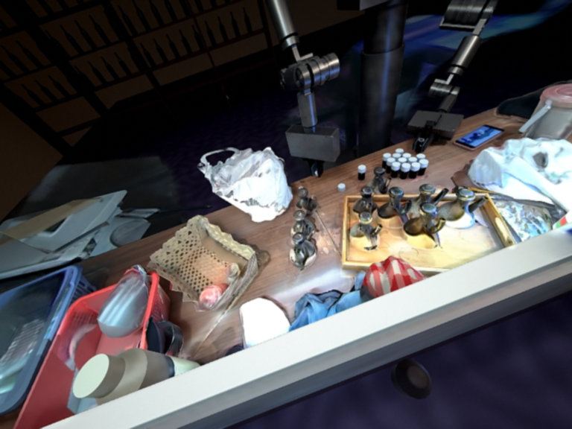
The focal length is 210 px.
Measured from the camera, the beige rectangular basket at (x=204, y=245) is 28.3 in away.
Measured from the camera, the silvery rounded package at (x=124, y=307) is 19.5 in away.
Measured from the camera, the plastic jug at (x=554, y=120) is 23.3 in away.
